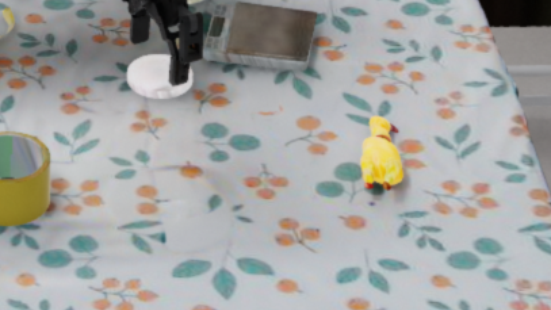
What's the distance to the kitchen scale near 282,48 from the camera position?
Approx. 3.05 m.
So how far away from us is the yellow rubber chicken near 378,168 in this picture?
Approx. 2.86 m.
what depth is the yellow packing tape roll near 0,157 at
Approx. 2.83 m.
